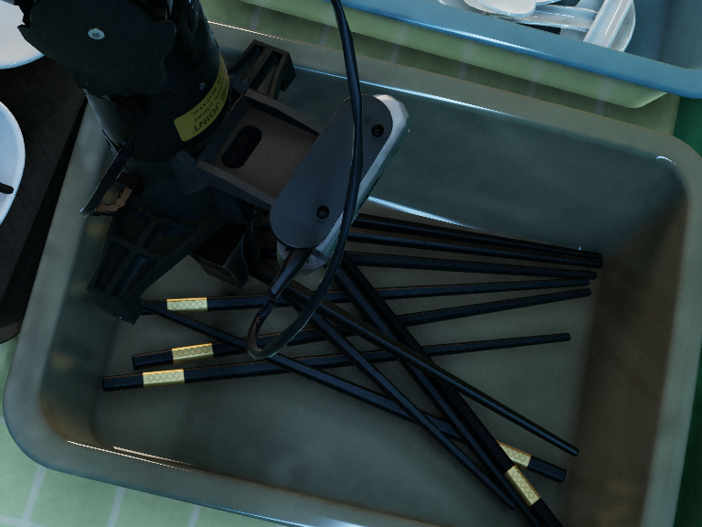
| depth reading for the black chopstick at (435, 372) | 0.82 meters |
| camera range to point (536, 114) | 0.83 meters |
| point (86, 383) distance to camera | 0.82 meters |
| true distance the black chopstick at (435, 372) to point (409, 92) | 0.14 meters |
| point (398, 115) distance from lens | 0.73 meters |
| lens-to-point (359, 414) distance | 0.86 meters |
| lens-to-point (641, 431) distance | 0.80 meters |
